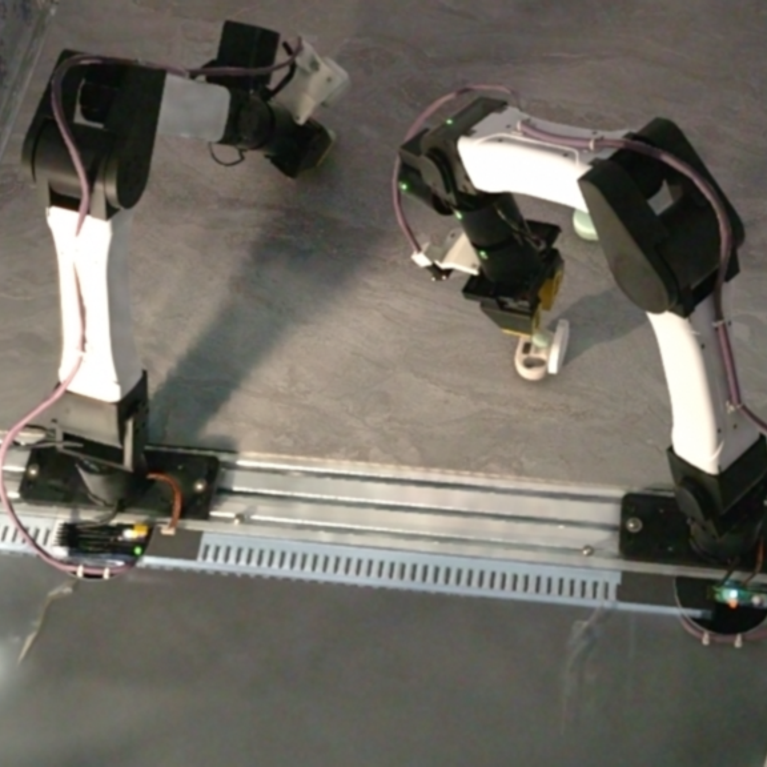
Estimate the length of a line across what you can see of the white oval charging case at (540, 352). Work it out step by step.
Actual span ≈ 6.1 cm
Edges: (515, 364), (566, 342)
Span in the image = √((566 − 515)² + (364 − 342)²) = 56 px
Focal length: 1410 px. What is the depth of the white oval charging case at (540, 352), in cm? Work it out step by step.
Depth = focal length × actual span / span in the image = 1410 × 6.1 / 56 = 153.6 cm
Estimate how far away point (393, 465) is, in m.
1.435
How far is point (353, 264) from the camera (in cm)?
157.4
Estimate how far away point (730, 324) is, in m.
1.155
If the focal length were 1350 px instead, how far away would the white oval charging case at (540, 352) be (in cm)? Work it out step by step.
Depth = focal length × actual span / span in the image = 1350 × 6.1 / 56 = 147.1 cm
